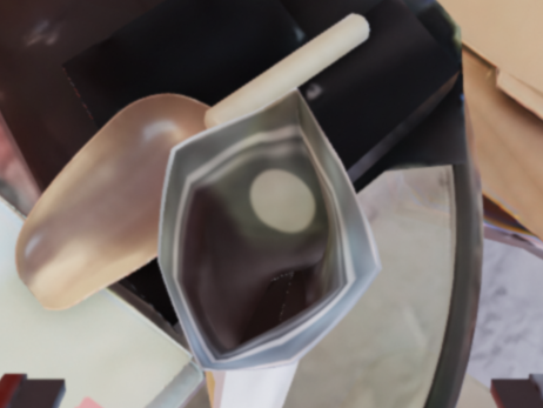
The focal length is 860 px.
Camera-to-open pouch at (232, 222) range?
about 27.9 centimeters

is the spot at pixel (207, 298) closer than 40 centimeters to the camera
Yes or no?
yes

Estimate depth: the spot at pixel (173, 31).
about 42.3 centimeters

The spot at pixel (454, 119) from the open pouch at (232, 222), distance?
about 20.3 centimeters

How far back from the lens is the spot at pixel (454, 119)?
about 44.5 centimeters

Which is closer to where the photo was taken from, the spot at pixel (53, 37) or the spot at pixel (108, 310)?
the spot at pixel (108, 310)

